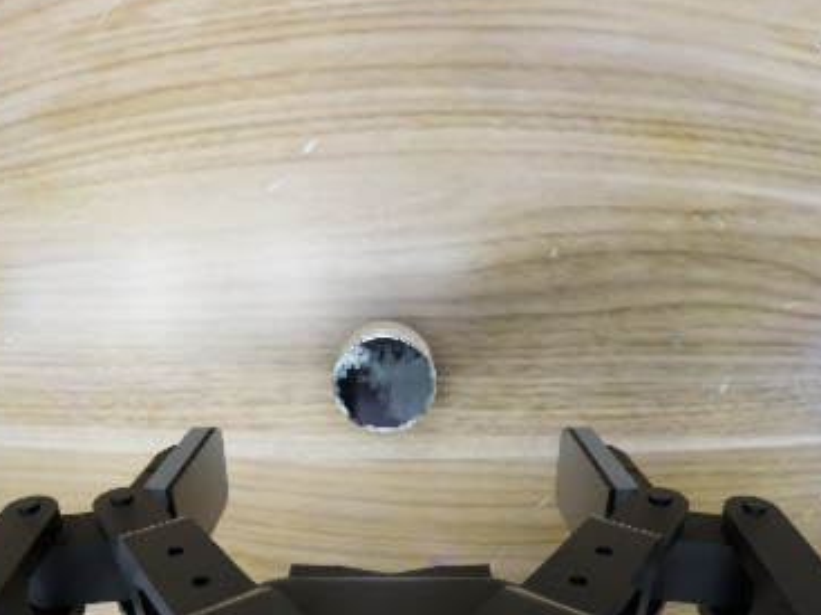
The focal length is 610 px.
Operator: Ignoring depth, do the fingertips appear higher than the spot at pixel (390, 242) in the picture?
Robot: no
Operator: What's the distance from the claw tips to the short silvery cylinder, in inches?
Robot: 2 inches
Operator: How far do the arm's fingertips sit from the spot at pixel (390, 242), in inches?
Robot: 3 inches
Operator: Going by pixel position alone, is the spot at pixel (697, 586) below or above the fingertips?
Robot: below
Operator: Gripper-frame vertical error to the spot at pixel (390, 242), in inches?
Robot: up 2 inches
